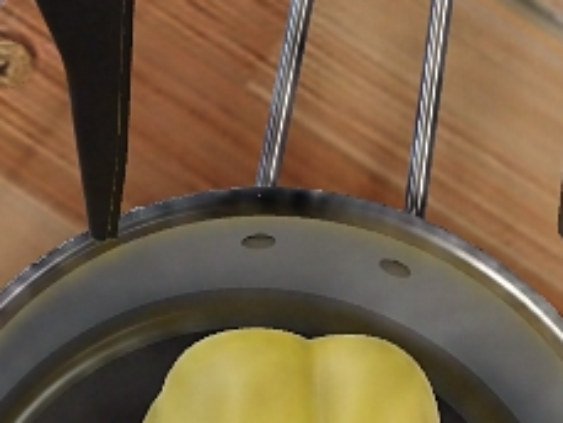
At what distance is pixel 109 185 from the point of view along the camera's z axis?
33.4cm

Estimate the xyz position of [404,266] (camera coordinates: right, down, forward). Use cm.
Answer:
(1.6, 0.7, 39.5)

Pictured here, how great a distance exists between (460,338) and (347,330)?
0.70 inches

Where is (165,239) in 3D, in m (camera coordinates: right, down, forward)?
(-0.015, 0.004, 0.390)

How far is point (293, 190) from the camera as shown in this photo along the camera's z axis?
1.273 feet

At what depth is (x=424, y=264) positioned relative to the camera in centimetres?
39.3

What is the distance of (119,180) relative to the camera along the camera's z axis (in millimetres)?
334

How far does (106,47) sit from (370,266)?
0.097 metres

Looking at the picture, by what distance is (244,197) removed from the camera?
1.270 feet

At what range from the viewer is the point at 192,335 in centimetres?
41.0

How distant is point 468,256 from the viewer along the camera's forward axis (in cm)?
38.8

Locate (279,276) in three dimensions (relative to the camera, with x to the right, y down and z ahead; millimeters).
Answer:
(0, 9, 406)

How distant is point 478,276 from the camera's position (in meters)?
0.388

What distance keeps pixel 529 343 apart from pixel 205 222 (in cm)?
4.6

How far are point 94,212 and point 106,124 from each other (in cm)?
1.9

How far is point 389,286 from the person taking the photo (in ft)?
1.319
